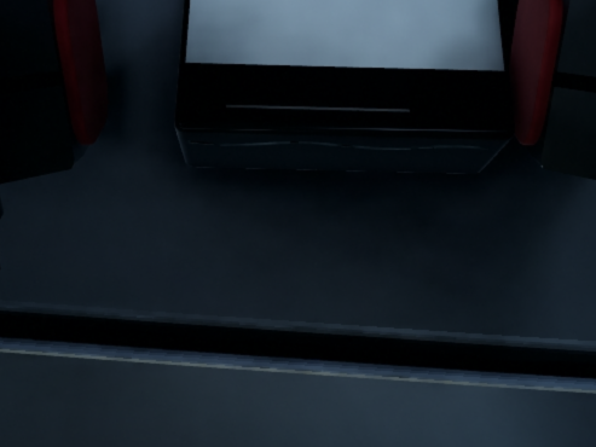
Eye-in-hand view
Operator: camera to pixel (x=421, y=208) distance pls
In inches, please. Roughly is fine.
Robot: 7 inches.
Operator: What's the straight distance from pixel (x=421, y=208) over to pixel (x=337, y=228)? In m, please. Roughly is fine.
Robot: 0.02 meters.
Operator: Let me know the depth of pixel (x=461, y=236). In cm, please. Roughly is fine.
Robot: 16 centimeters.
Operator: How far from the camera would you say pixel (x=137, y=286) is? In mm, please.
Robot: 159 millimeters.
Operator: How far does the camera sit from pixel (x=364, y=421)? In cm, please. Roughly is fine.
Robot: 59 centimeters.
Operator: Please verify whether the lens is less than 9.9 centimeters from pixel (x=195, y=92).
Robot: No.
